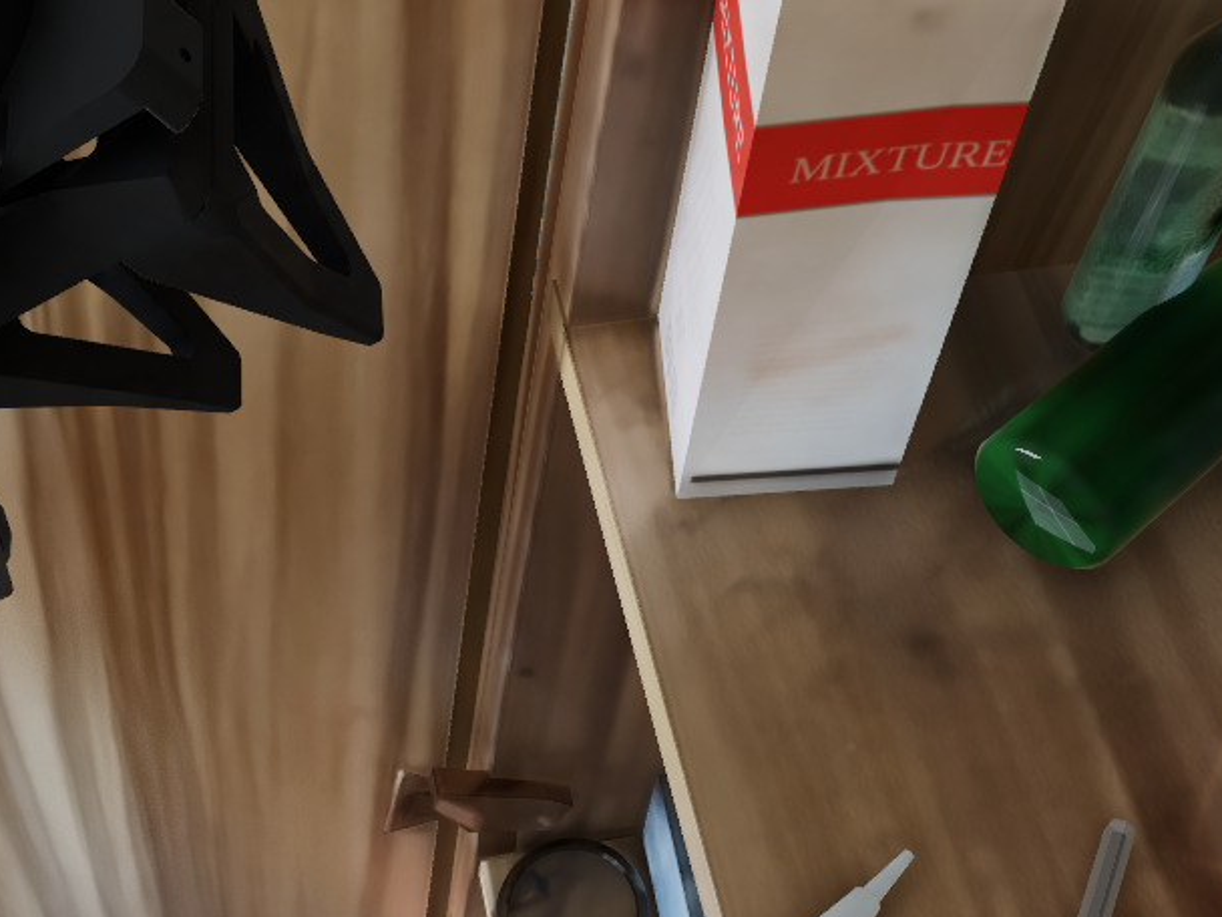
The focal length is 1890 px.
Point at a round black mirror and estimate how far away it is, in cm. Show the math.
Location: (581, 907)
Opposite edges: (494, 913), (649, 913)
Size in pixels = 649 - 494 = 155 px
True size ~ 7.2 cm
Distance from the camera = focal length * true size / size in pixels = 1890 * 7.2 / 155 = 87.8 cm
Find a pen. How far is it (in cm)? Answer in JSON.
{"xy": [1100, 889], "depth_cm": 46.3}
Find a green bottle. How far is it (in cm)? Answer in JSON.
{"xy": [1132, 238], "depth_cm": 51.8}
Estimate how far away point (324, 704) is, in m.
0.747
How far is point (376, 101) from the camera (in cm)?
47.0
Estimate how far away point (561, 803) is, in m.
0.834
